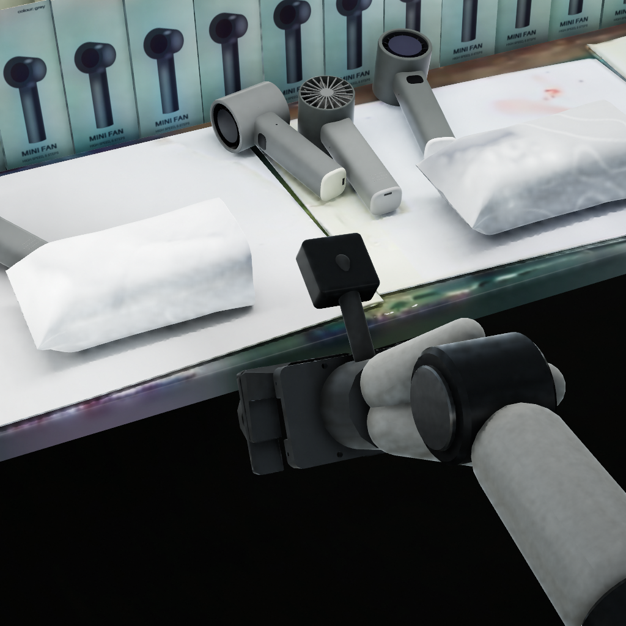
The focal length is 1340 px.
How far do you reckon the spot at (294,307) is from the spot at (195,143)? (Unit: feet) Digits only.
1
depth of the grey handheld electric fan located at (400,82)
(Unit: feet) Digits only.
4
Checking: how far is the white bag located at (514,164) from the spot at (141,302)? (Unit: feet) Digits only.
1
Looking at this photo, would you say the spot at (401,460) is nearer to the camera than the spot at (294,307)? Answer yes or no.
No.
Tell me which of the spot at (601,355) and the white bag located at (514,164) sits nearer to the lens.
white bag located at (514,164)
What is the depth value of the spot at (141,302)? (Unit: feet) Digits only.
4
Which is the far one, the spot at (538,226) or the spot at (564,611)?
spot at (538,226)
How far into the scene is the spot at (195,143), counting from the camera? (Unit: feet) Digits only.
4
